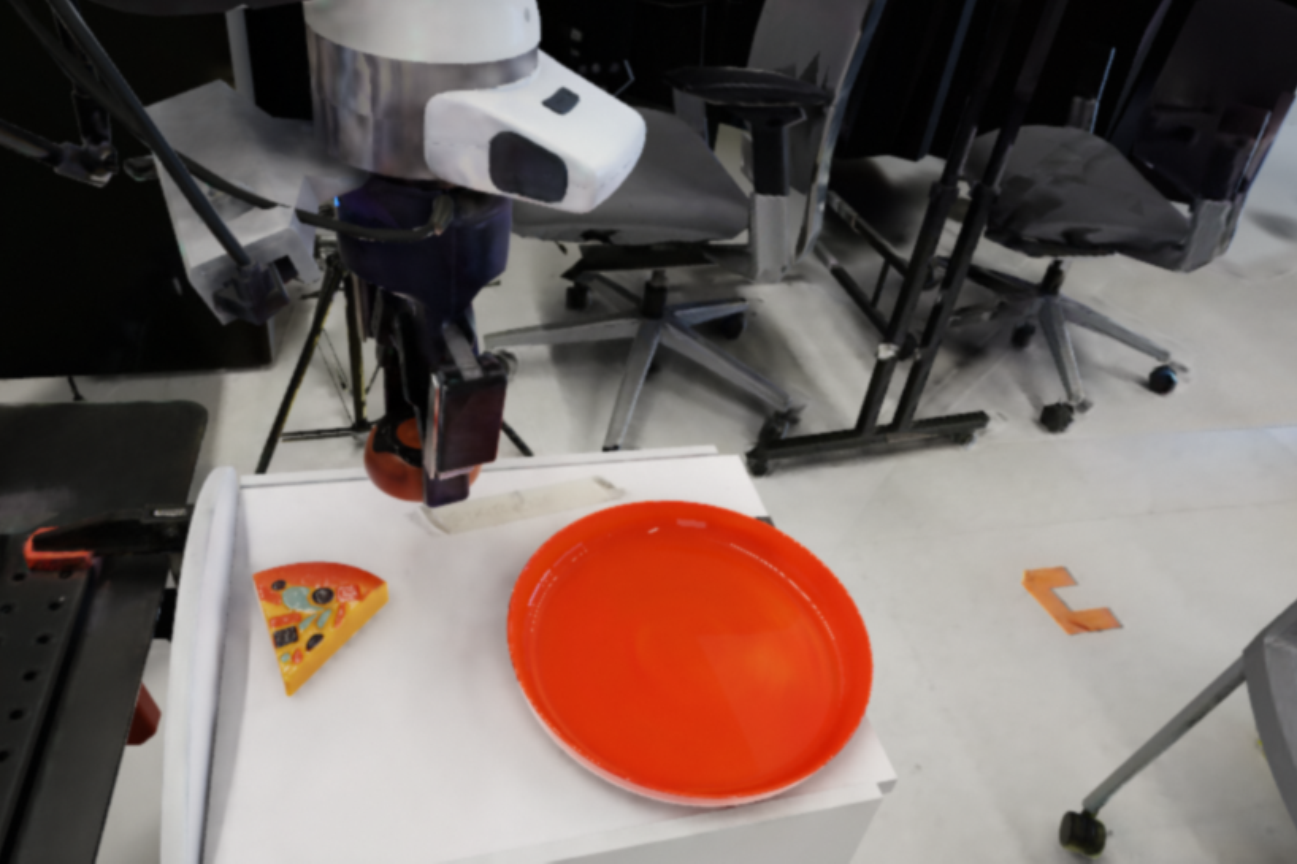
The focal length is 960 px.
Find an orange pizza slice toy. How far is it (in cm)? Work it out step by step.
Location: (300, 609)
Endpoints: (268, 635), (388, 599)
Size in the image = √((388 - 268)² + (635 - 599)²) = 125 px
Physical size ≈ 6.0 cm
Depth = focal length · physical size / size in the image = 960 · 6.0 / 125 = 46.1 cm
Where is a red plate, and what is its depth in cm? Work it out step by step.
Location: (682, 672)
Endpoints: (509, 653), (871, 653)
Size in the image = 871 - 509 = 362 px
Physical size ≈ 18.2 cm
Depth = focal length · physical size / size in the image = 960 · 18.2 / 362 = 48.3 cm
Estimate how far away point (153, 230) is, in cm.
172.5
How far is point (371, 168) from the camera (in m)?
0.363
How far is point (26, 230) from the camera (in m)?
1.662
